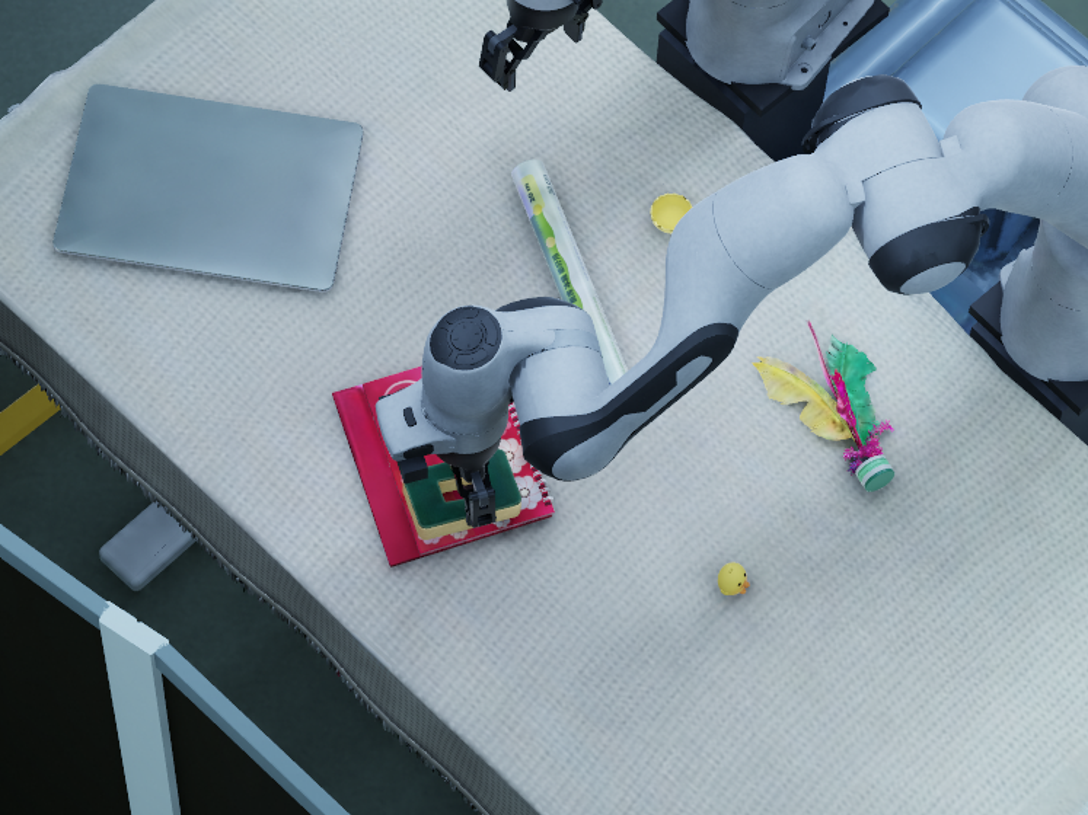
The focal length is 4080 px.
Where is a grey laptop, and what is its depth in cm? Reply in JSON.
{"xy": [214, 201], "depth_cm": 445.4}
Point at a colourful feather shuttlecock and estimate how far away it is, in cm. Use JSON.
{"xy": [858, 366], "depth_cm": 443.8}
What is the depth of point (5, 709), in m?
3.554
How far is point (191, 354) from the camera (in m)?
4.389
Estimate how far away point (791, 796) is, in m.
4.221
